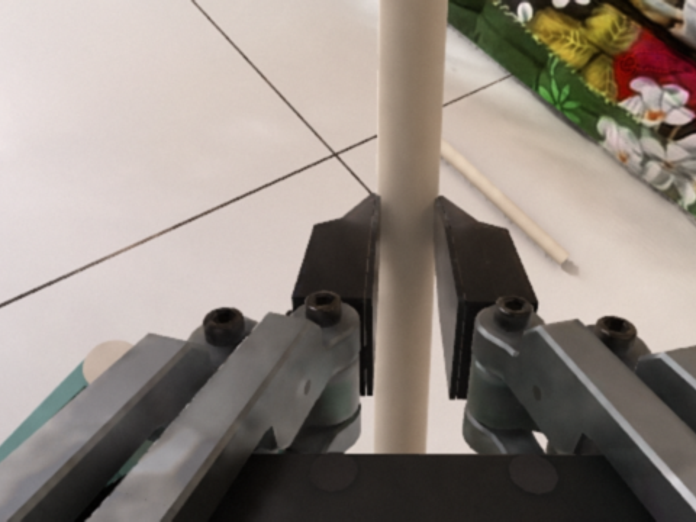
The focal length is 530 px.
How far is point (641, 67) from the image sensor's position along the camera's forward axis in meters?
0.568

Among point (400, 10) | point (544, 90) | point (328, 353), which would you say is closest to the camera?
point (328, 353)

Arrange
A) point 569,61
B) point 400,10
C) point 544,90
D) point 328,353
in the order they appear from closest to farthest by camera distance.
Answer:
point 328,353 < point 400,10 < point 569,61 < point 544,90

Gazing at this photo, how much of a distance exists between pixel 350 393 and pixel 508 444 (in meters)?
0.024

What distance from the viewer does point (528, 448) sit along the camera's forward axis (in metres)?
0.074

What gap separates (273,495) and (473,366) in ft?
0.121

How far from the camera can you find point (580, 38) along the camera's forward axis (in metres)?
0.597

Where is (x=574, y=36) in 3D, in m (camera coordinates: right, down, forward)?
(0.267, -0.264, 0.601)

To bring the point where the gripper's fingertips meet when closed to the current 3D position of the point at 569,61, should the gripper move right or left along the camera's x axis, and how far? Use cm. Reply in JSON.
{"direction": "right", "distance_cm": 25.2}

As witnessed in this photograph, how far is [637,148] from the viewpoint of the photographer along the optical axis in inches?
23.97

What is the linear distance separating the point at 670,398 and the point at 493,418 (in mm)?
27

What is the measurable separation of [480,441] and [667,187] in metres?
0.657

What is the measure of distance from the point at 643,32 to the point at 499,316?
0.646m

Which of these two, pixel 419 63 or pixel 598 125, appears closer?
pixel 419 63

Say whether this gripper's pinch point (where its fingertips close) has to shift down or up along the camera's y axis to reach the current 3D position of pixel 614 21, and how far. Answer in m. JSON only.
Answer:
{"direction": "up", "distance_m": 0.260}

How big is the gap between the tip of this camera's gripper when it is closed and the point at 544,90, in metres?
0.609

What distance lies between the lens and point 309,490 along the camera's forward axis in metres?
0.050

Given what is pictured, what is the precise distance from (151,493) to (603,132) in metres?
0.697

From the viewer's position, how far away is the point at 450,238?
9.8 cm

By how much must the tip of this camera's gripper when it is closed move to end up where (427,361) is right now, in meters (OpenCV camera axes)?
(0.006, 0.042, 0.004)

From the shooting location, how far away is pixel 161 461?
0.149ft

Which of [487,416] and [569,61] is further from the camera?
[569,61]

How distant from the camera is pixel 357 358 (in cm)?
7.7

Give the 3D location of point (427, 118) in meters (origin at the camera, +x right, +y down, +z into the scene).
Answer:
(0.018, -0.033, 0.120)

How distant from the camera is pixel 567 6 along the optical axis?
59.7 centimetres

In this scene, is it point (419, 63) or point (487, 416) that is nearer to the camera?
point (487, 416)

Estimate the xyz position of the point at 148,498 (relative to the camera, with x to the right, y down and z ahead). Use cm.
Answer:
(-1.5, 1.8, 4.2)
